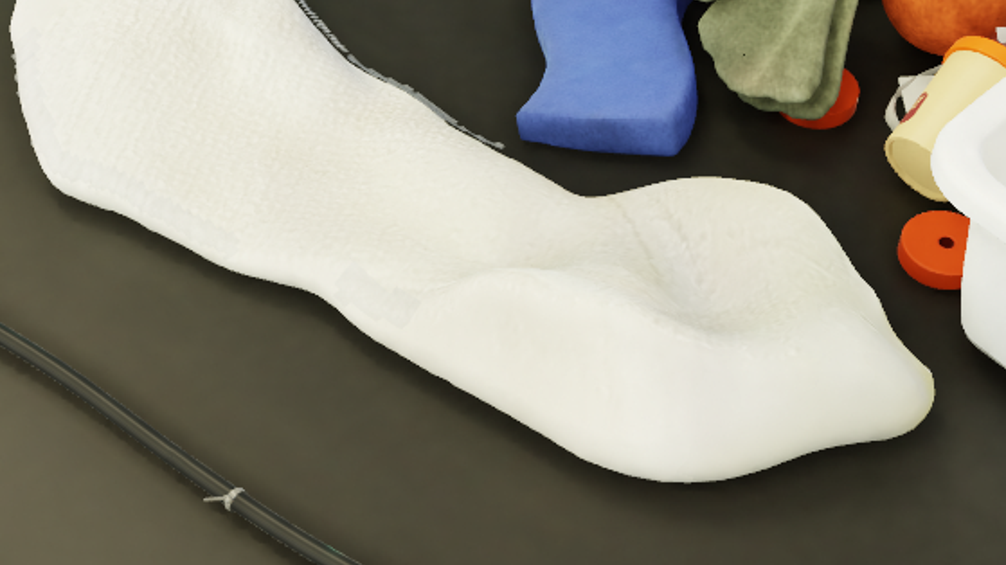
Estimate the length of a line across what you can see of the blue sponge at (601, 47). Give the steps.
Physical size: about 6.6 cm
Opposite edges: (540, 43), (690, 54)
Size in pixels = sqrt((690 - 540)^2 + (54 - 43)^2) = 150 px
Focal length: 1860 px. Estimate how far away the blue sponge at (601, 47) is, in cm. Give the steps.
Distance from the camera = focal length * physical size / size in pixels = 1860 * 6.6 / 150 = 81.8 cm
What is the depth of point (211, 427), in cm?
66.8
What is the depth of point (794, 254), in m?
0.68
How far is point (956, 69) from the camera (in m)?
0.75
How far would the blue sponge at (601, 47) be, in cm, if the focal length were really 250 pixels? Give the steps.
Distance from the camera = focal length * physical size / size in pixels = 250 * 6.6 / 150 = 11.0 cm
